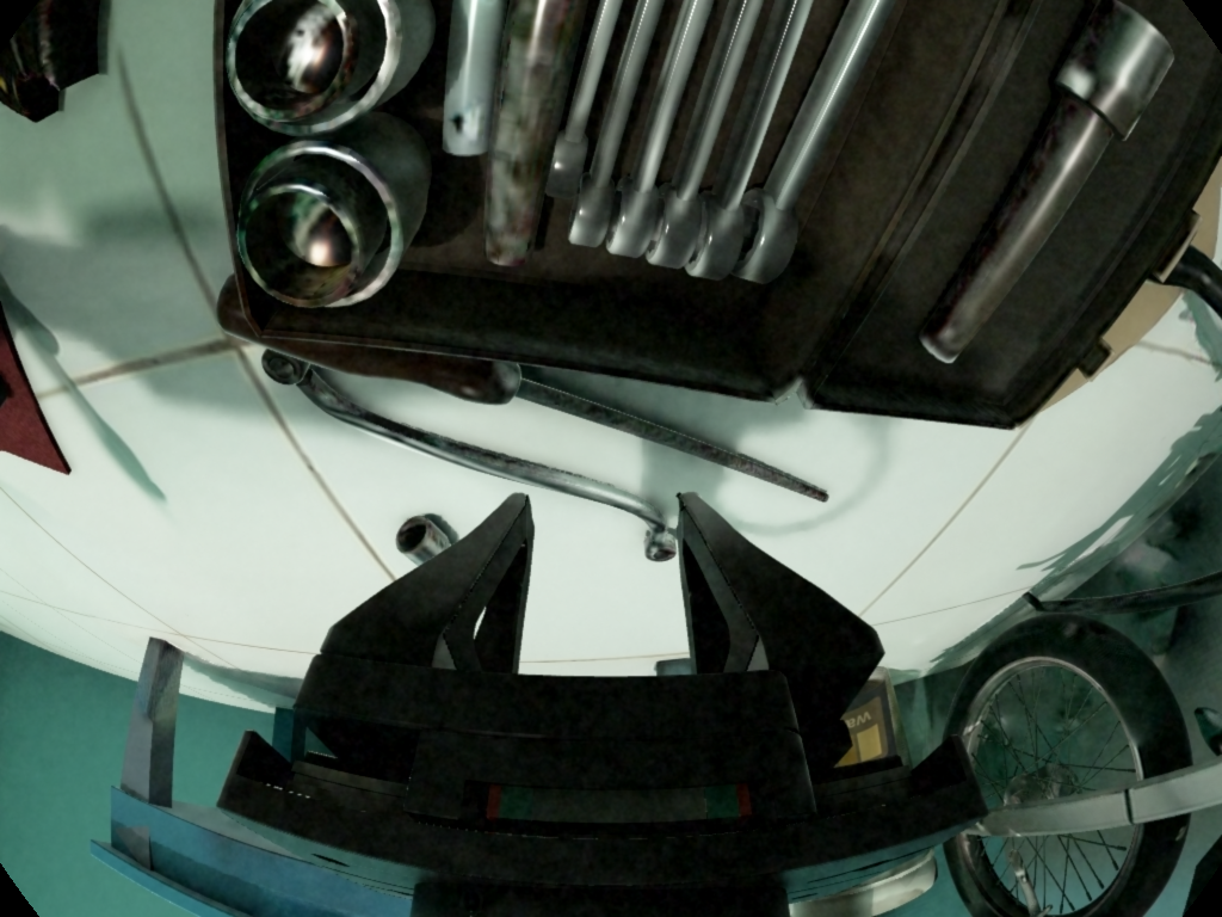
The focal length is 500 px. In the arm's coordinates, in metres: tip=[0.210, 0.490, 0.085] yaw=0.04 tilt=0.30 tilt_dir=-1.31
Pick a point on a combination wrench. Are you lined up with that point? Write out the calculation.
Combination wrench: pixel (673, 242)
Spot straight below the gripper: (592, 333)
Gap right in the image ≈ 0.022 m
Gap up in the image ≈ 0.052 m
Image right, in the arm's axes = (cos(yaw), sin(yaw)) = (cos(0.04), sin(0.04)) = (0.999, 0.040)
Image up, in the arm's axes = (-sin(yaw), cos(yaw)) = (-0.040, 0.999)
Move = gap right × image right + gap up × image up = 0.022 × (0.999, 0.040) + 0.052 × (-0.040, 0.999) = (0.020, 0.053) m
Goal = tip + move = (0.210, 0.490) + (0.020, 0.053) = (0.230, 0.543) m
Distance to move = √(0.020² + 0.053²) = 0.057 m
Lined up (within 0.02 m)? 0.057 ≥ 0.02, so no
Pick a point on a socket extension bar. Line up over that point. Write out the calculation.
Socket extension bar: pixel (1044, 196)
Spot straight below the gripper: (592, 333)
Gap right in the image ≈ 0.132 m
Gap up in the image ≈ 0.092 m
Image right, in the arm's axes = (cos(yaw), sin(yaw)) = (cos(0.04), sin(0.04)) = (0.999, 0.040)
Image up, in the arm's axes = (-sin(yaw), cos(yaw)) = (-0.040, 0.999)
Move = gap right × image right + gap up × image up = 0.132 × (0.999, 0.040) + 0.092 × (-0.040, 0.999) = (0.128, 0.097) m
Goal = tip + move = (0.210, 0.490) + (0.128, 0.097) = (0.338, 0.587) m
Distance to move = √(0.128² + 0.097²) = 0.161 m
Lined up already (within 0.02 m)? 0.161 ≥ 0.02, so no
